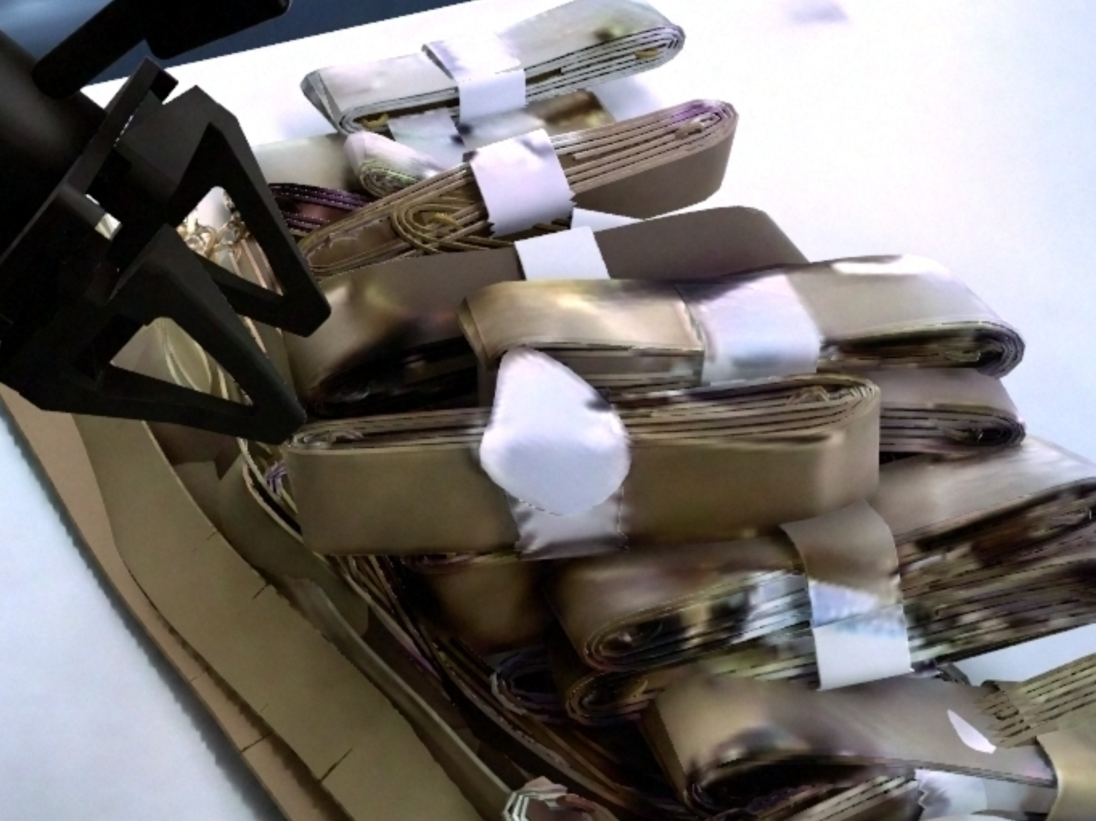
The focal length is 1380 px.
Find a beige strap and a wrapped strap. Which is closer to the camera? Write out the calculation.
Beige strap: pixel (267, 651), depth ≈ 51.3 cm
Wrapped strap: pixel (675, 601), depth ≈ 44.4 cm
Depths: 44.4 < 51.3
Closer: wrapped strap
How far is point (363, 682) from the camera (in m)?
0.497
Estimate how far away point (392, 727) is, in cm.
48.8
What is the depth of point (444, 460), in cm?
46.5
